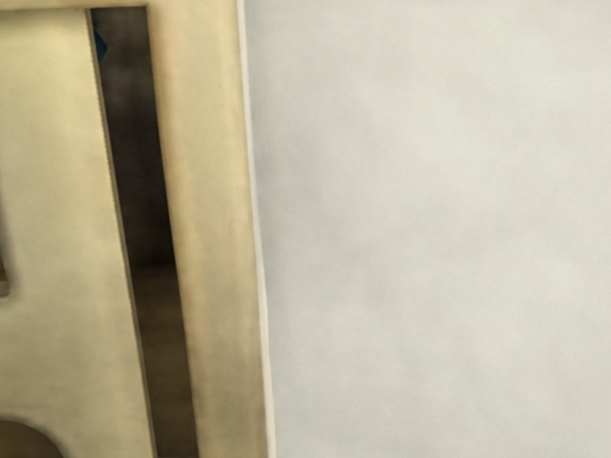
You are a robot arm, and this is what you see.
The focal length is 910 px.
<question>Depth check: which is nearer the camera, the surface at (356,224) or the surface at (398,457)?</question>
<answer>surface at (356,224)</answer>
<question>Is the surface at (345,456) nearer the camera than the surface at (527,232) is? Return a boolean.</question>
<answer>false</answer>
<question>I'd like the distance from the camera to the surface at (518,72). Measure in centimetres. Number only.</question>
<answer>25.7</answer>
